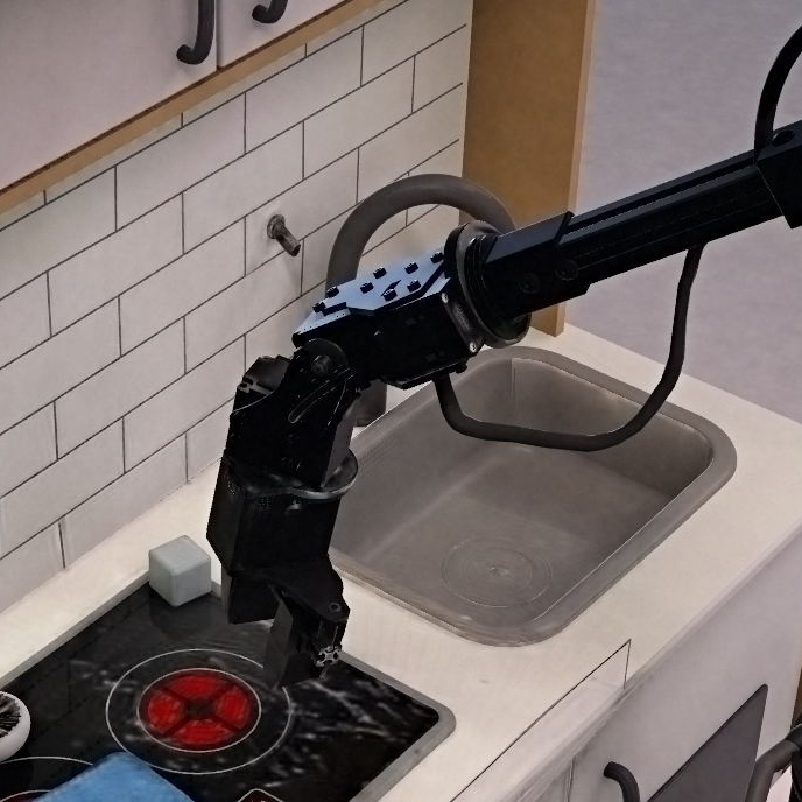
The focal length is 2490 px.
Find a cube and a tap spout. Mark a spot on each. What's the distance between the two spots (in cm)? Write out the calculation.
Cube: at (169, 564), depth: about 127.6 cm
Tap spout: at (482, 209), depth: about 136.3 cm
Offset across the image: about 25.4 cm
Depth offset = 136.3 - 127.6 = 8.7 cm
Total distance = sqrt(offset across the image^2 + depth offset^2) = sqrt(25.4^2 + 8.7^2) = 26.8 cm
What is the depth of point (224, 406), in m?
1.380
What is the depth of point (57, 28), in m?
1.040
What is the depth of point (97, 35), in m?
1.062
